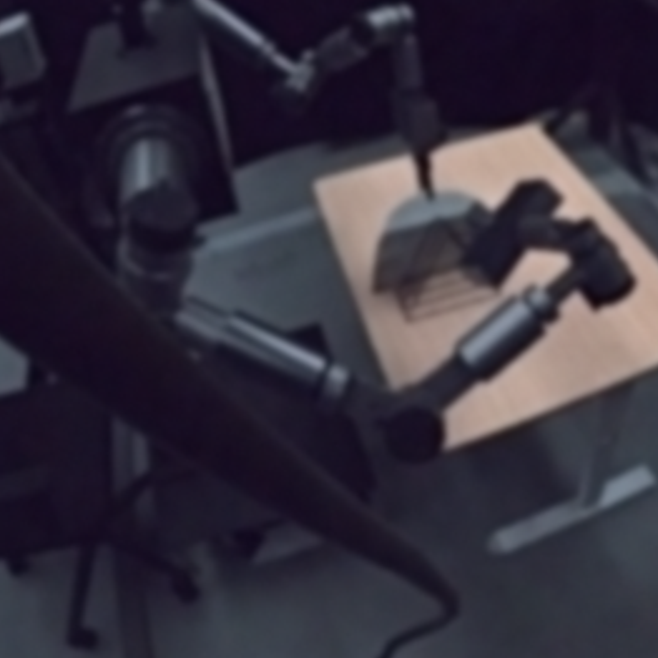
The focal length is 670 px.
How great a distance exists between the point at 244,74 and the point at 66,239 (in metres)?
2.72

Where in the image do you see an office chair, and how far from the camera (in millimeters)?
(13, 460), 1430 millimeters

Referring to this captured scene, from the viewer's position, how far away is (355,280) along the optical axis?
4.435 ft

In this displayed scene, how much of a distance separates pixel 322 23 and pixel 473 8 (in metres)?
0.63

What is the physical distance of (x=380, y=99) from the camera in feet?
9.26

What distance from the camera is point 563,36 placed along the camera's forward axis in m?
2.47

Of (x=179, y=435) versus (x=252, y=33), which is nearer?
(x=179, y=435)

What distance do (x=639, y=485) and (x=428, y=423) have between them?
45.81 inches

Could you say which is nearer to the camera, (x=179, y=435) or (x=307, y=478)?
(x=179, y=435)

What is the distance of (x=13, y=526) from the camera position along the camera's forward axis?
4.323ft

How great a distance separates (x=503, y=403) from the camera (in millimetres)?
1096

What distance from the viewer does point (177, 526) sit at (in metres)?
1.42

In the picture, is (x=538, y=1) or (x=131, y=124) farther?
(x=538, y=1)

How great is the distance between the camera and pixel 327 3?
249.8 centimetres

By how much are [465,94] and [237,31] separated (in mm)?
1818

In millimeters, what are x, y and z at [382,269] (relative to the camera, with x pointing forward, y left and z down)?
(1230, -100, -109)

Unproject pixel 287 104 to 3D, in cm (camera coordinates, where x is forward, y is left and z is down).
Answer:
(123.0, 9.0, -42.2)

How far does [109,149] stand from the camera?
792 mm
